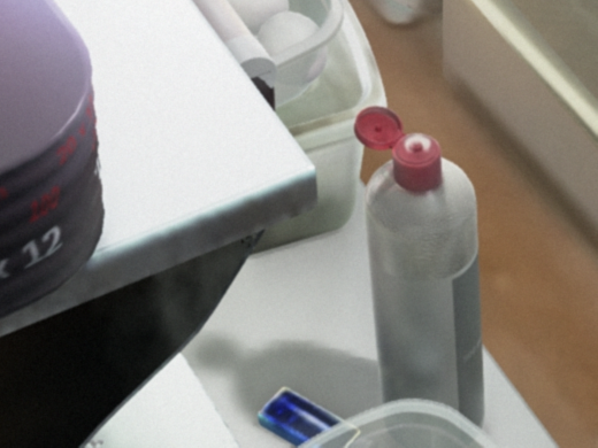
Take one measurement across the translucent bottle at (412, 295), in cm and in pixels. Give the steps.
Physical size ≈ 6.2 cm
Opposite edges: (371, 297), (479, 292)
Size in the image = sqrt((479 - 371)^2 + (297 - 292)^2) = 108 px
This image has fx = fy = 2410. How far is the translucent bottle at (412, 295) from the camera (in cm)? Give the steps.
Depth = focal length * physical size / size in the image = 2410 * 6.2 / 108 = 138.4 cm
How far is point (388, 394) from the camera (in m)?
1.437
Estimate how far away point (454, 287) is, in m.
1.352
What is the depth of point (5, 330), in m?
0.775
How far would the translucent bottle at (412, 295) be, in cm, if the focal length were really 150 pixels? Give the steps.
Depth = focal length * physical size / size in the image = 150 * 6.2 / 108 = 8.6 cm
